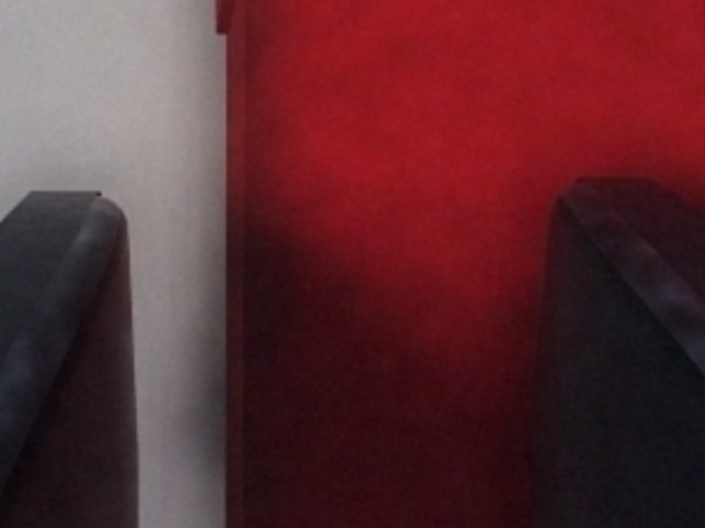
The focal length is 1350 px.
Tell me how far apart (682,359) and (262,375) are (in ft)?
0.127

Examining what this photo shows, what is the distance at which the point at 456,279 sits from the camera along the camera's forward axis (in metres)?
0.090

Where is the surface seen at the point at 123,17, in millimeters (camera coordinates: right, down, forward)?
(-16, -17, 93)

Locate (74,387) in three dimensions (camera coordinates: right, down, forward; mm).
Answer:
(-12, 5, 58)

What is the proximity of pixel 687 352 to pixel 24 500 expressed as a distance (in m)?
0.027

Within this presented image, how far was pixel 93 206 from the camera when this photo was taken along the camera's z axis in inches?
2.90

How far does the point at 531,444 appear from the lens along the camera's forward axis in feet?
0.279

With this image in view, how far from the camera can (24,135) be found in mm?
95

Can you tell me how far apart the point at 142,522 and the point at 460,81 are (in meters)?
0.041

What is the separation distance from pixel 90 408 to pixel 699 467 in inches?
1.05

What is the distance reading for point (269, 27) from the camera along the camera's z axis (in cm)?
8.5

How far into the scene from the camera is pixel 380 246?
0.292 ft

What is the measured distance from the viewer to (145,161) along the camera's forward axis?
0.096 m

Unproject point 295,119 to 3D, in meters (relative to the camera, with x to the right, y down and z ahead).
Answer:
(-0.004, -0.009, 0.087)

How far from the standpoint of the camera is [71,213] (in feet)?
0.236

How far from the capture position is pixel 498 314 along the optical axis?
0.298ft

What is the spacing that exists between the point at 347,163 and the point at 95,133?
0.77 inches
